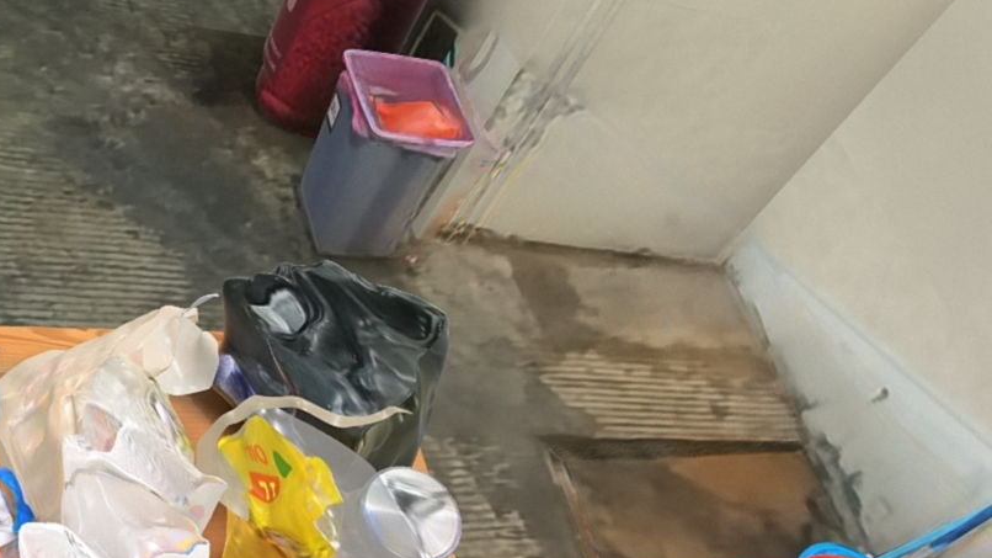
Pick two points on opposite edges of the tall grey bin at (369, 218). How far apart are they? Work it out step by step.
Actual size ≈ 27.8 cm
Edge pixels: (314, 147), (415, 218)
Apparent size = √((415 - 314)² + (218 - 147)²) = 123 px
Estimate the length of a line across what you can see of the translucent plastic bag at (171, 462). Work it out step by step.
Actual size ≈ 14.5 cm
Edge pixels: (82, 419), (225, 488)
Apparent size = √((225 - 82)² + (488 - 419)²) = 159 px
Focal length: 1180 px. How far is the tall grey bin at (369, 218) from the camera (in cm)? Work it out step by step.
Distance from the camera = focal length · actual size / apparent size = 1180 · 27.8 / 123 = 266.7 cm
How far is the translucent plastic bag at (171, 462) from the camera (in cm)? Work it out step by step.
Distance from the camera = focal length · actual size / apparent size = 1180 · 14.5 / 159 = 107.6 cm
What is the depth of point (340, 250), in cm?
262.7
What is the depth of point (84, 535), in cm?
103.1
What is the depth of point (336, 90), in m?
2.513
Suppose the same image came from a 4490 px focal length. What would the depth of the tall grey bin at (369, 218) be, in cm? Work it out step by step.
Distance from the camera = focal length · actual size / apparent size = 4490 · 27.8 / 123 = 1014.8 cm
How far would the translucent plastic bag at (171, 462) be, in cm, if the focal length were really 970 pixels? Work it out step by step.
Distance from the camera = focal length · actual size / apparent size = 970 · 14.5 / 159 = 88.5 cm
